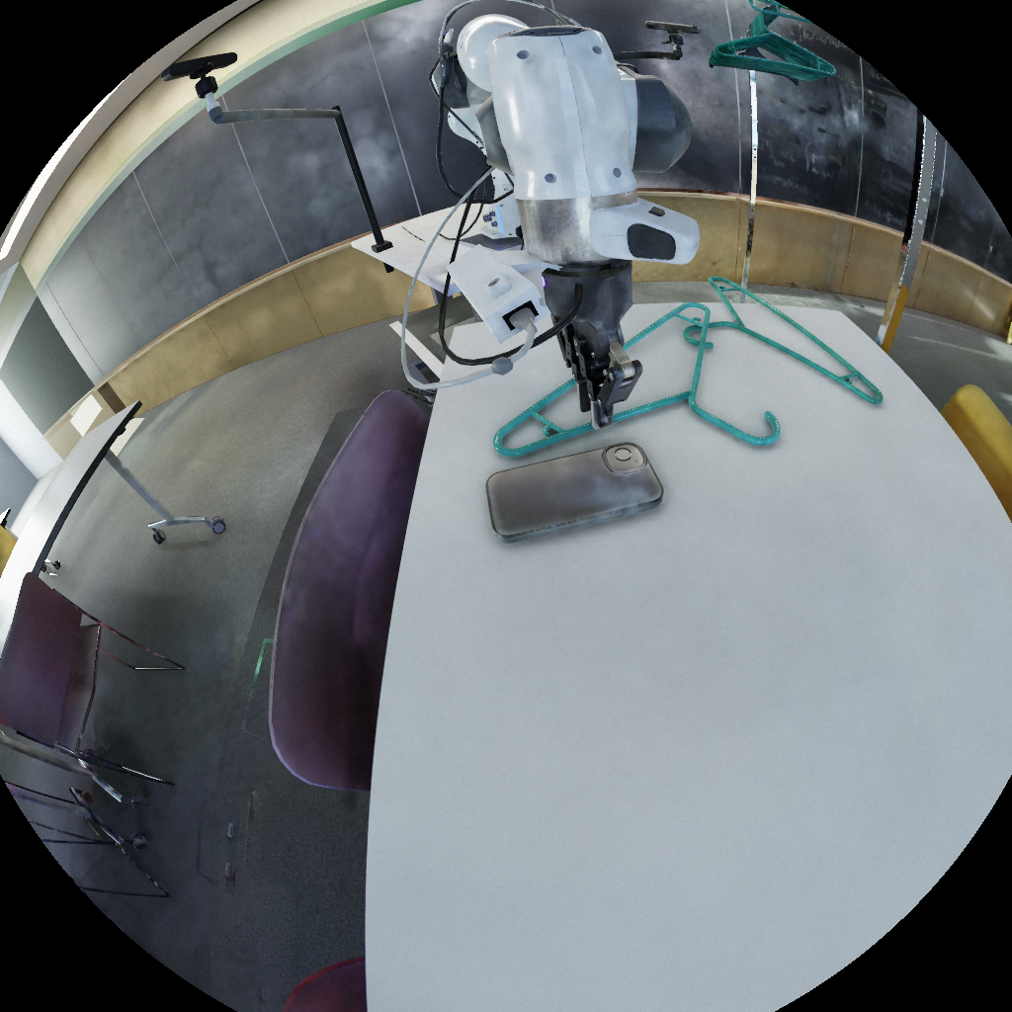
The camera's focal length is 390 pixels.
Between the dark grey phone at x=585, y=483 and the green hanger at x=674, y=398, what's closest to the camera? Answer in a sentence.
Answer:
Of the dark grey phone at x=585, y=483 and the green hanger at x=674, y=398, the shallower in depth is the dark grey phone.
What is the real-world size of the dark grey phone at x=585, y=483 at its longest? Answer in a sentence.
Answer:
The estimated length of the dark grey phone at x=585, y=483 is 152 mm.
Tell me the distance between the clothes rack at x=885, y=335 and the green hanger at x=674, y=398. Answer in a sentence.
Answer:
The distance separating the clothes rack at x=885, y=335 and the green hanger at x=674, y=398 is roughly 494 mm.
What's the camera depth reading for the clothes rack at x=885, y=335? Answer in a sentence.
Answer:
From the look of it, the clothes rack at x=885, y=335 is 402 mm from the camera.
